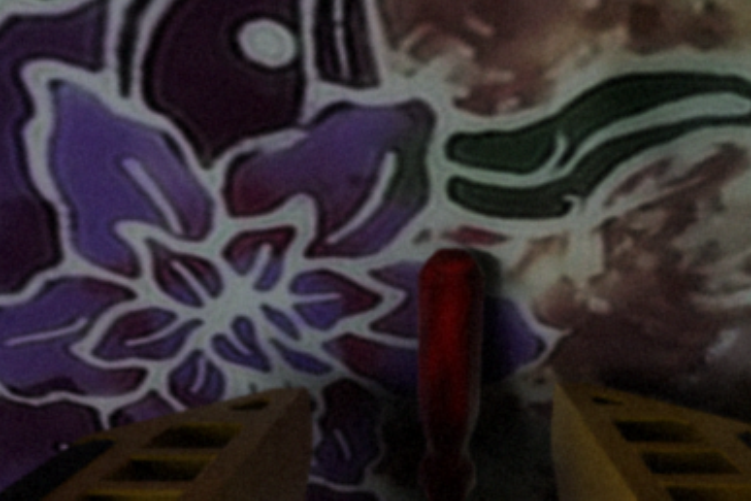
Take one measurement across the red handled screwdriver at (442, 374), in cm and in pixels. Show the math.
Actual span: about 1.0 cm
Edges: (419, 374), (479, 374)
Span in the image = 479 - 419 = 60 px
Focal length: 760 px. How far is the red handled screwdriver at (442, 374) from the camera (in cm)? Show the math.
Distance from the camera = focal length * actual span / span in the image = 760 * 1.0 / 60 = 12.7 cm
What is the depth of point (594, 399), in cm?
12.4
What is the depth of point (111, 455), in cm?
9.8
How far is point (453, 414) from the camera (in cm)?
13.4
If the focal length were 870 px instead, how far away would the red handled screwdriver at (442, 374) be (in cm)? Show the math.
Distance from the camera = focal length * actual span / span in the image = 870 * 1.0 / 60 = 14.5 cm
